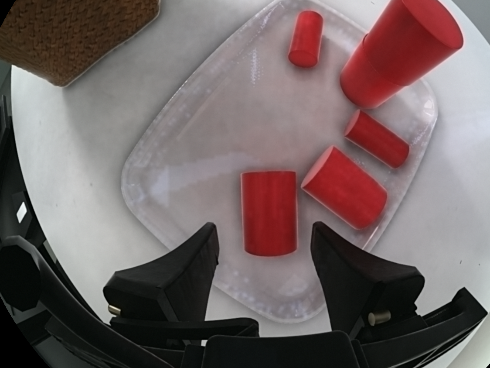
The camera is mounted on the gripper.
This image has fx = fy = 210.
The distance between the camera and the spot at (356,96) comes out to 14.5 cm.
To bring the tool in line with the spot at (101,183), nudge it left.
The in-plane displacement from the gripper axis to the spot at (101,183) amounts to 15.0 cm left and 1.5 cm up.
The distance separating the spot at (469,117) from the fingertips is 27.4 cm.
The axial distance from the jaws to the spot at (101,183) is 4.3 cm.
